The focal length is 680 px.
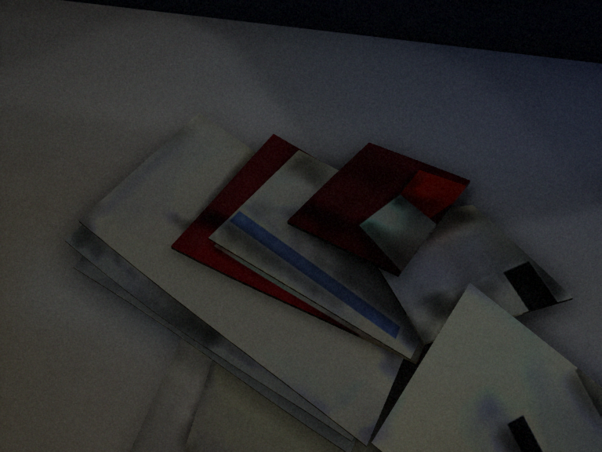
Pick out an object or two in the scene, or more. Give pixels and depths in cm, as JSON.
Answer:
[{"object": "red packet", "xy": [396, 196], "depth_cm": 21.8}, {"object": "envelope", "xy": [173, 203], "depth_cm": 22.1}]

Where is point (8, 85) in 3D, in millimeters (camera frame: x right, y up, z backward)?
(-112, 54, -259)

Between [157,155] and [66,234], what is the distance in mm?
40

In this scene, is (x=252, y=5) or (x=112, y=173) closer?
(x=112, y=173)

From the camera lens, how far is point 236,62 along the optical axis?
0.261 meters

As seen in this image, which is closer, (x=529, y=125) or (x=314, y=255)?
(x=314, y=255)

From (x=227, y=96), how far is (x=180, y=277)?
8.1cm

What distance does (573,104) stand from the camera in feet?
0.806

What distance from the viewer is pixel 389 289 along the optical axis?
0.201 m

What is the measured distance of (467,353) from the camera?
0.610ft

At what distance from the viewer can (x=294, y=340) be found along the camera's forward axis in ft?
0.632

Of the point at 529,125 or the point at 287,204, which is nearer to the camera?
the point at 287,204

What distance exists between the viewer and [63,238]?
0.226 metres

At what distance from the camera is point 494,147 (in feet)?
0.781

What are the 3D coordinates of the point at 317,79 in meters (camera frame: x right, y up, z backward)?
(0.006, 0.055, -0.255)

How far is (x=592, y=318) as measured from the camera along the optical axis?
8.14 inches

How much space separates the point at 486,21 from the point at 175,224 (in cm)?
14.2

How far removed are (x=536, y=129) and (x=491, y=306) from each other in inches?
3.18
